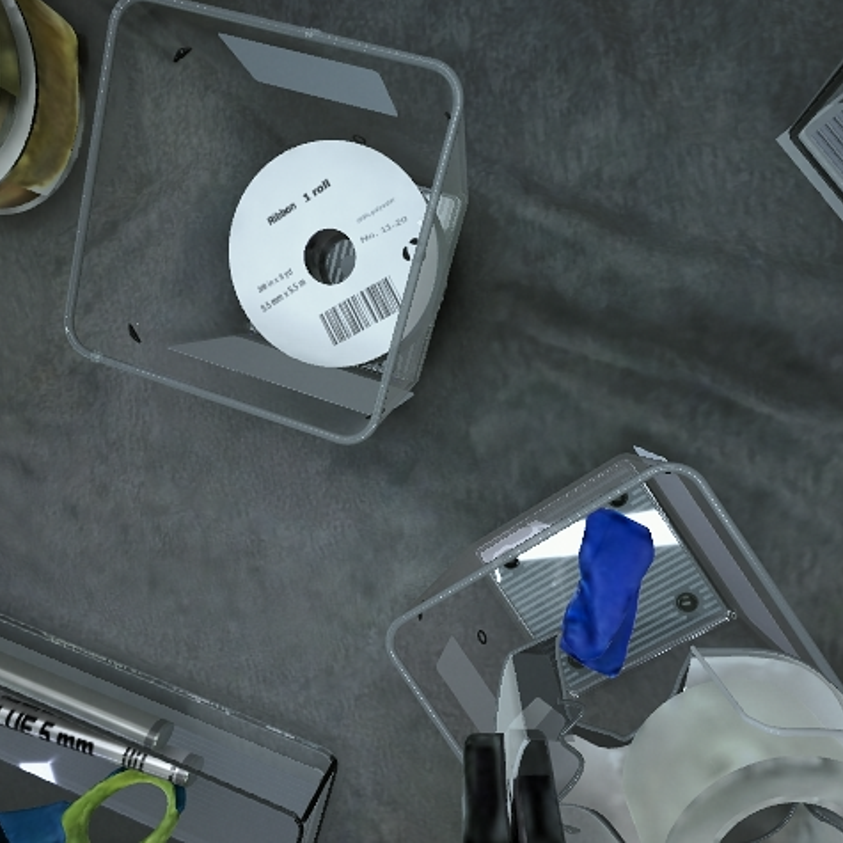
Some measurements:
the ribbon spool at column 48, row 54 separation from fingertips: 12 inches
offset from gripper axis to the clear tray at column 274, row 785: 4 inches to the left, 5 inches down
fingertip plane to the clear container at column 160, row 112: 4 inches
